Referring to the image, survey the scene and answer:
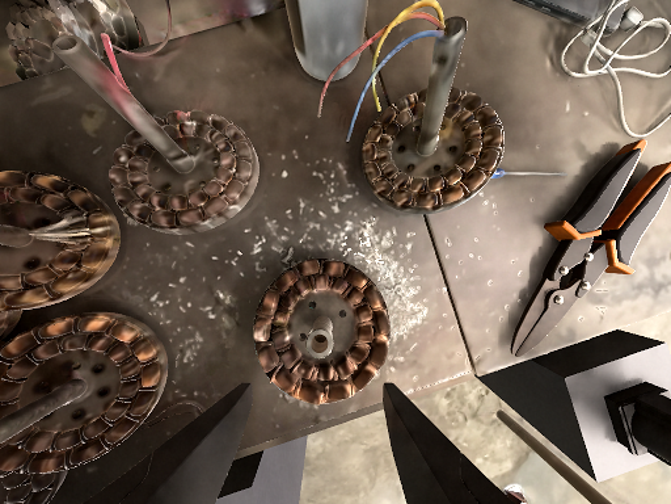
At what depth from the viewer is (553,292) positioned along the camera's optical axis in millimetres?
237

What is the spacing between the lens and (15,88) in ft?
0.78

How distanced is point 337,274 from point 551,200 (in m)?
0.28

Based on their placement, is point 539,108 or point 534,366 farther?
point 534,366

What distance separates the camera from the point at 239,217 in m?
0.24

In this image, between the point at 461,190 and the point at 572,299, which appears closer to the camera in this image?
the point at 461,190

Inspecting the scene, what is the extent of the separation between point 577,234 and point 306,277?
1.013 ft

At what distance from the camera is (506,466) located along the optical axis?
1.18 meters

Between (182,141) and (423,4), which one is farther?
(182,141)

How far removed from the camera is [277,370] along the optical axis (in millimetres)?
188

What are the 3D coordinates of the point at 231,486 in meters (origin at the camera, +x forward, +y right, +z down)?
(0.257, -0.131, 0.295)

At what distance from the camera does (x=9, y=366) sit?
0.19 m

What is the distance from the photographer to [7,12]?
0.901ft

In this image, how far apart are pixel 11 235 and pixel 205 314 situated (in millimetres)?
175

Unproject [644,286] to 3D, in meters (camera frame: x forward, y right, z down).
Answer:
(0.256, 0.388, 0.044)

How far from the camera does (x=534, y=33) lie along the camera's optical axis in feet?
0.83

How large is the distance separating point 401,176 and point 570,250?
0.727 feet

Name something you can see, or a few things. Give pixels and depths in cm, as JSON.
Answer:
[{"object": "copper wound stator", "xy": [292, 314], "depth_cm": 20.7}, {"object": "white cable", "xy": [631, 17], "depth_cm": 24.4}]
